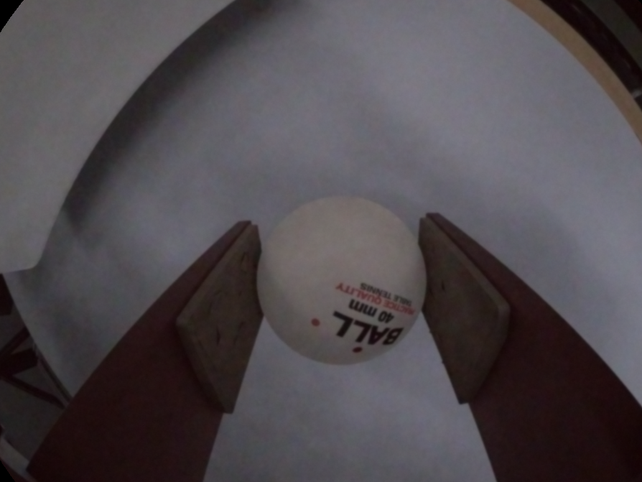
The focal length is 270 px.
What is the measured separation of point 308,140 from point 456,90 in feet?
0.298

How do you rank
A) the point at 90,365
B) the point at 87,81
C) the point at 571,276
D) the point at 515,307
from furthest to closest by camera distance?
the point at 90,365
the point at 571,276
the point at 87,81
the point at 515,307

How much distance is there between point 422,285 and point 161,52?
139mm

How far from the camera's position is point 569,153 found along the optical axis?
0.390 feet

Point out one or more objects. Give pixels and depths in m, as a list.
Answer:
- white ping pong ball (329, 283): 0.045 m

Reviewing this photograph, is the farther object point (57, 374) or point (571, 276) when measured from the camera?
point (57, 374)

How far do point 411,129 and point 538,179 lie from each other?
0.084m

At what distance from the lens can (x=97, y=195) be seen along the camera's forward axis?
0.140 metres

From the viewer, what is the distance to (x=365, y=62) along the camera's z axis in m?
0.129

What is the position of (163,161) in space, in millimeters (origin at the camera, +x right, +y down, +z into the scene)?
(-92, -46, 136)

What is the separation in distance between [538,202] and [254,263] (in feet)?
0.510

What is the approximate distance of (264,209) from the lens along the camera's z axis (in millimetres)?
131

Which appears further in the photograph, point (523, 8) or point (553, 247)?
point (523, 8)

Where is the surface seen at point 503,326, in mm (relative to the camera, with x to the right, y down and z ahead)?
(24, 11, 29)

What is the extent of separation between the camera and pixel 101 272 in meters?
0.138

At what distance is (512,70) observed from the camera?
123 millimetres

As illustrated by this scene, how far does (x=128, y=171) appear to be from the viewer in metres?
0.138

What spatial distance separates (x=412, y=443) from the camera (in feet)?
0.402
